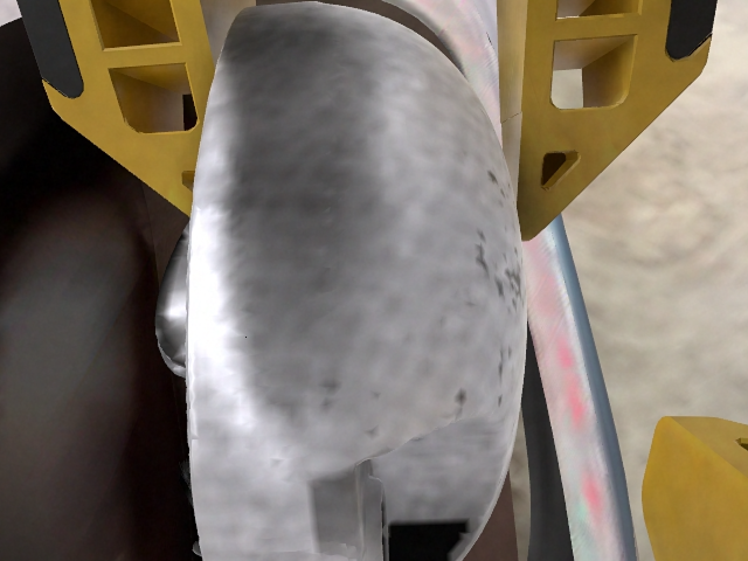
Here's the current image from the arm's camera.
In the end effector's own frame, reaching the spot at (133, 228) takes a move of 5 in left, 5 in down and 13 in forward.
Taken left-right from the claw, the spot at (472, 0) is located 2 in right.
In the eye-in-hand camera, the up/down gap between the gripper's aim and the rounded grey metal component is 1 in up.
